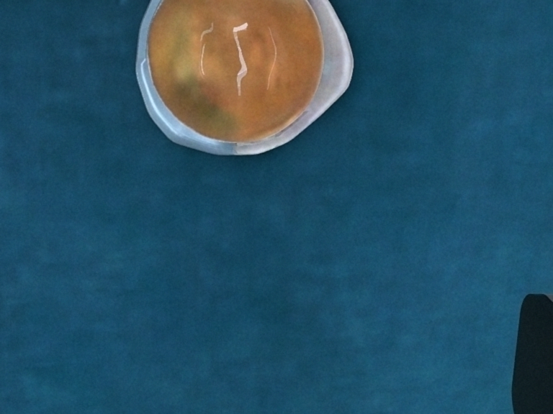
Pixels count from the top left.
> What's the left-right separation from the fingertips to the spot at pixel column 75, row 213, in inches?
3.6 inches left or so.
> Is the gripper pointing at the spot at pixel column 56, row 163 tightly enough, meaning within 2 inches? Answer yes or no.
No.
> Range to the spot at pixel column 467, row 173, in inches?
12.3 inches, roughly.
> Say whether the spot at pixel column 467, row 173 is left of the gripper. Answer yes or no.
No.
